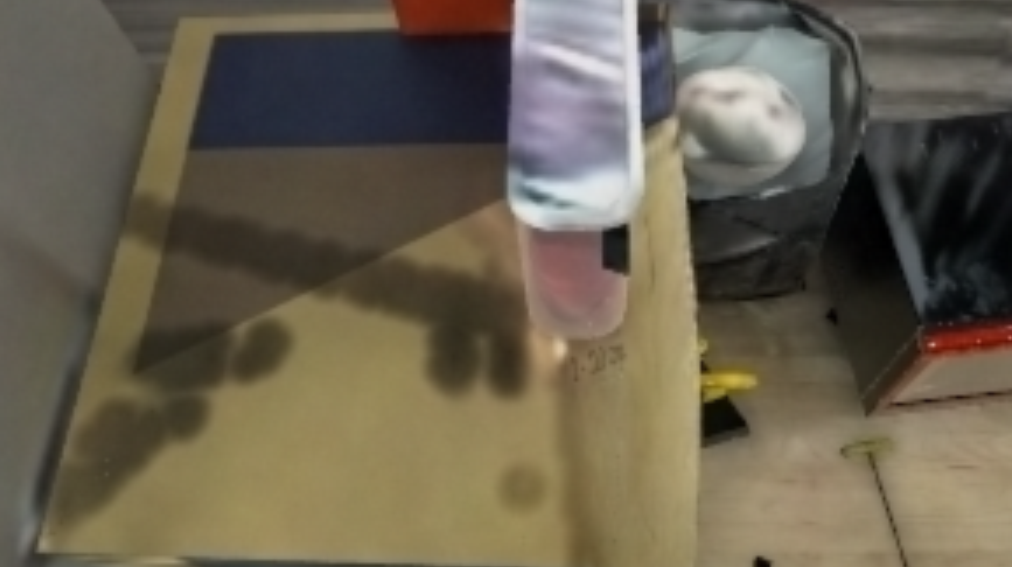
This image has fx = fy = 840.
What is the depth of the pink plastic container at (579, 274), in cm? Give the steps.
True size ≈ 11.0 cm
Edges: (521, 276), (630, 276)
Size in pixels = 630 - 521 = 109 px
Distance = focal length * true size / size in pixels = 840 * 11.0 / 109 = 84.8 cm
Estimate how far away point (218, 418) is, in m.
0.940
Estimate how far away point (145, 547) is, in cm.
87.6
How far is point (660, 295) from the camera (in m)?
0.994
